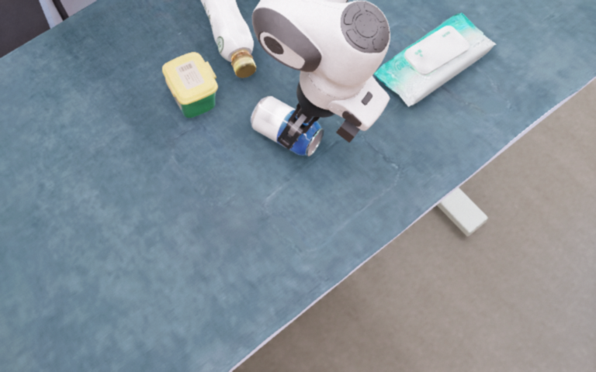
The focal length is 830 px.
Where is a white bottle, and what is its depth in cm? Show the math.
Pixel: (229, 32)
Edges: (213, 34), (245, 22)
Apparent span = √((245 - 213)² + (34 - 22)²) = 34 px
Physical span ≈ 6.1 cm
Depth = focal length × physical span / apparent span = 830 × 6.1 / 34 = 148.9 cm
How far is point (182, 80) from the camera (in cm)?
139.1
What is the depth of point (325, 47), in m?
1.063
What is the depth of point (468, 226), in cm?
214.5
